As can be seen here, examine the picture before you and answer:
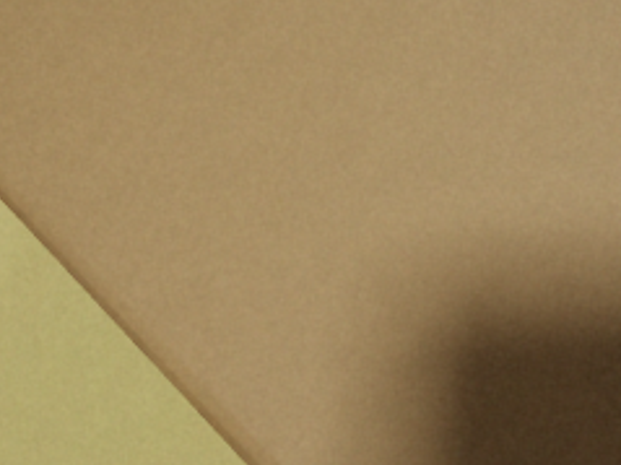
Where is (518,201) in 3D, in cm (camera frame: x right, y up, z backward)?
(1.8, 0.3, -10.0)

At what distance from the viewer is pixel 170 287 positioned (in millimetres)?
106

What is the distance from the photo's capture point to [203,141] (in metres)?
0.113

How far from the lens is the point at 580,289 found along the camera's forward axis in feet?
0.310

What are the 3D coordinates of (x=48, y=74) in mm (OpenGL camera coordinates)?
(-27, 16, -124)

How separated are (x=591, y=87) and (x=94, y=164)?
4.8 cm

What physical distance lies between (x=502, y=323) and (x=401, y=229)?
1.3 centimetres

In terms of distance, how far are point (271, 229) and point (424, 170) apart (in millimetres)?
15

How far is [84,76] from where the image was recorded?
0.122 meters

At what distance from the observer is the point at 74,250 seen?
0.367ft

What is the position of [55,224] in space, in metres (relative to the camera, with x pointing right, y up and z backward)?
(-0.024, 0.001, -0.114)

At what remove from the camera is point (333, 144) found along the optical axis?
0.109m

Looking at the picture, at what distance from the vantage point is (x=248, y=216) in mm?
108

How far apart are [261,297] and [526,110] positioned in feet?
0.095

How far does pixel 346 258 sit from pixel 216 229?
1.3 centimetres

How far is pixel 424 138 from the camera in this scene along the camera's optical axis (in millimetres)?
106

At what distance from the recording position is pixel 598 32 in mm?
106
